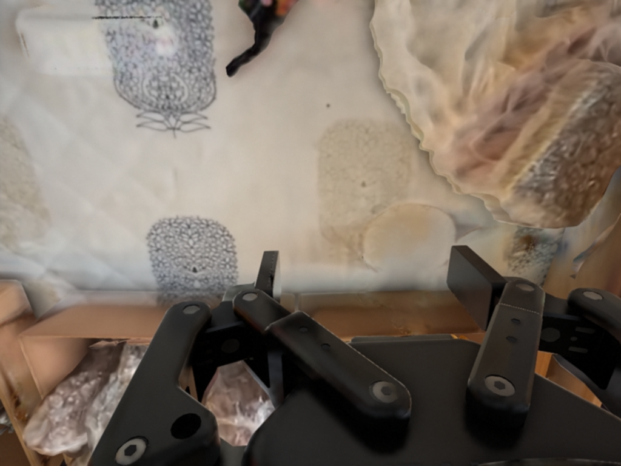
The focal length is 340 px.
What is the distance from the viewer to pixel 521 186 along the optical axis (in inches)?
9.61

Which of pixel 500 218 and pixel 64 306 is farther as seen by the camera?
pixel 64 306

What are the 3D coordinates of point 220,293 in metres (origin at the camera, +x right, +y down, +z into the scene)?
(-0.092, 0.062, 0.353)

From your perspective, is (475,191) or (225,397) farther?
(225,397)

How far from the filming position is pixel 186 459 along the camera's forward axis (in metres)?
0.07

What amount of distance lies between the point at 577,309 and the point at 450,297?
240mm

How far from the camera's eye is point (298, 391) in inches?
3.23

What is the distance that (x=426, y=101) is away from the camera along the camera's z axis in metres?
0.26

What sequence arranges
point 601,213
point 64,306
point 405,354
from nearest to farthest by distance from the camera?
point 405,354
point 601,213
point 64,306

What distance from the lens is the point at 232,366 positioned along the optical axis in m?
0.37

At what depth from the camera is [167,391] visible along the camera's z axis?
3.10 inches

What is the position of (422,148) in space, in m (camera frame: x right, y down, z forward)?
(0.095, -0.071, 0.290)

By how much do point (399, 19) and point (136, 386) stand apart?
0.27 metres

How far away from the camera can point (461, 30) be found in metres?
0.24

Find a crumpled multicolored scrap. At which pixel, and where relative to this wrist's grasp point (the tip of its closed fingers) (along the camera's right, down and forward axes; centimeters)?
(259, 10), offset (-6.0, -16.0, 5.6)

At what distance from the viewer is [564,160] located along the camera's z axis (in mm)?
235

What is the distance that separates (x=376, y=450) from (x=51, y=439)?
0.34m

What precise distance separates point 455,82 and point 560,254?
203 millimetres
